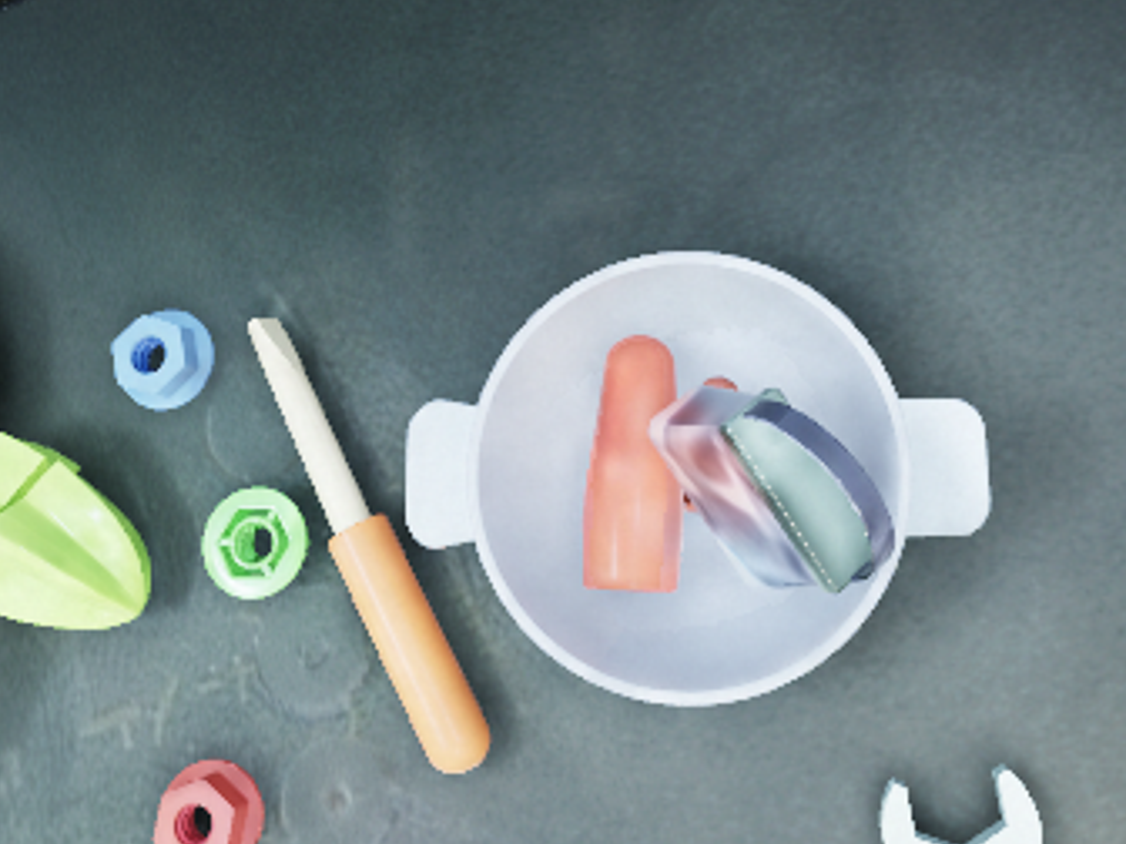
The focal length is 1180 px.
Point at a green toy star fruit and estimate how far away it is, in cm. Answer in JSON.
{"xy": [102, 577], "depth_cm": 36.2}
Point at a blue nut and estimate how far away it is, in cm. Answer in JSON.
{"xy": [192, 370], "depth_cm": 39.4}
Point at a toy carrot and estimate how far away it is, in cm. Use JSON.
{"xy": [631, 547], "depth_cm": 33.2}
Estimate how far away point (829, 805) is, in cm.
34.5
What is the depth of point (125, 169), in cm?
42.1
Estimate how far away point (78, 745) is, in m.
0.38
